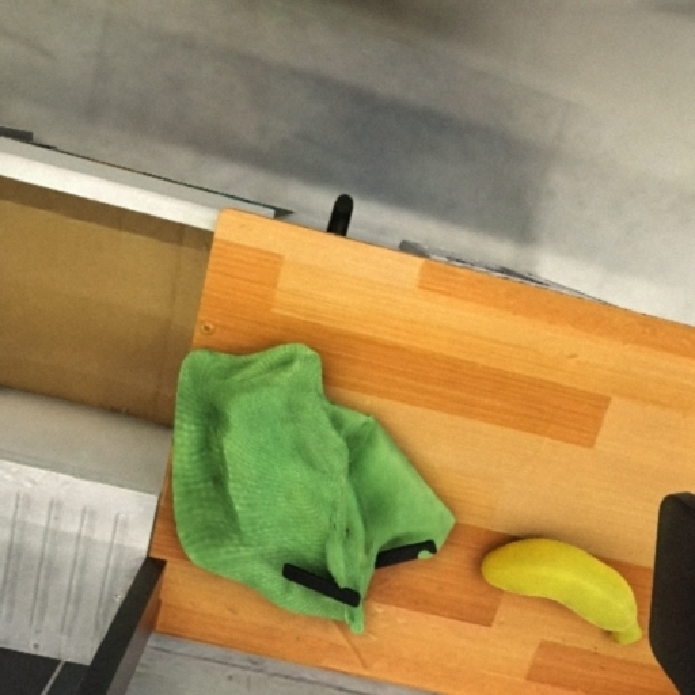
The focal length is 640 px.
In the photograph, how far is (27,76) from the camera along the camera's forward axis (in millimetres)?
835

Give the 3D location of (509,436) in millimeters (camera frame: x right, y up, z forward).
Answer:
(88, -48, 347)

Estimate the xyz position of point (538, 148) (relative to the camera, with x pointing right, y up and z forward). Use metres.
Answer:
(0.257, 0.268, 0.863)

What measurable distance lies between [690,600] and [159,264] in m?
0.38

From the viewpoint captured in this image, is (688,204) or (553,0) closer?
(553,0)

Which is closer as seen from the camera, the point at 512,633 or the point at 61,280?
the point at 512,633

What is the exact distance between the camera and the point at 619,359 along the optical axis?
1.110ft

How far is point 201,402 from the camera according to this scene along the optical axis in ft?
1.04

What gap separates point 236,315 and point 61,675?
23.2 centimetres

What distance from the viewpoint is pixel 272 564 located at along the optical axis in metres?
0.35

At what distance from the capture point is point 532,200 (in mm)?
878

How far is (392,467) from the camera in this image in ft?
1.12

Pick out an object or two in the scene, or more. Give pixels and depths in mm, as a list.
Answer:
- green towel (273, 463): 316 mm
- yellow banana (550, 578): 333 mm

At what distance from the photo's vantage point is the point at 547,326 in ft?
1.10

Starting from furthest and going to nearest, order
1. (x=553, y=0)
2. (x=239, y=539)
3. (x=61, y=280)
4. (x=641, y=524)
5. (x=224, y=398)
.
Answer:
(x=553, y=0) → (x=61, y=280) → (x=641, y=524) → (x=239, y=539) → (x=224, y=398)

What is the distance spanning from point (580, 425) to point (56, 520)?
0.29m

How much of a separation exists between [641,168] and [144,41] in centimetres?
68.1

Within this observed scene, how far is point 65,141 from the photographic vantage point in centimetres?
85.4
